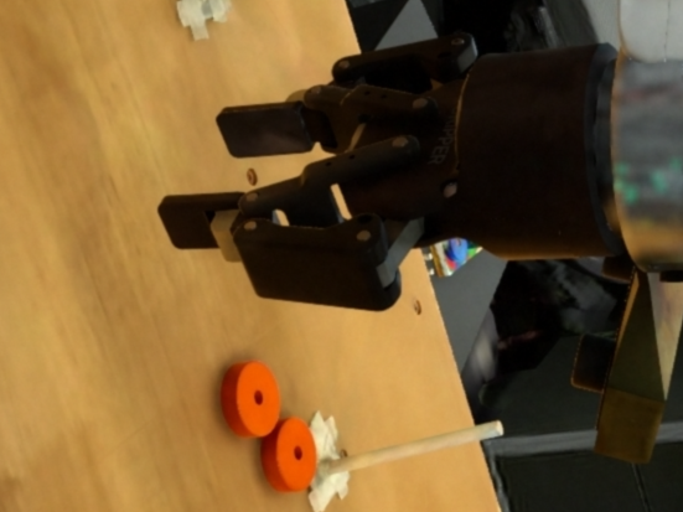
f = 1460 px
1. In the actual world, the peg stand at <326, 471> is how far from the orange ring at <248, 384>? Give it in centimeters.
The distance separating the peg stand at <326, 471> and the orange ring at <248, 384> is roughly 8.3 cm.
2. Where along the depth axis is the spot at <223, 388>, counting from the camera? Give it in centimeters.
The range from the camera to the spot at <223, 388> is 69.7 cm.
3. Depth to the peg stand at <326, 471>, please. Give it in centimeters.
The distance from the camera to the peg stand at <326, 471> is 75.7 cm.
4. Is the gap between the camera and the orange ring at <248, 384> smaller than 100 cm? Write 1 for yes and 0 for no.
1
5. Estimate how far from the lens the spot at <564, 88> is. Give it in centimeters.
The picture puts the spot at <564, 88> at a depth of 48.2 cm.
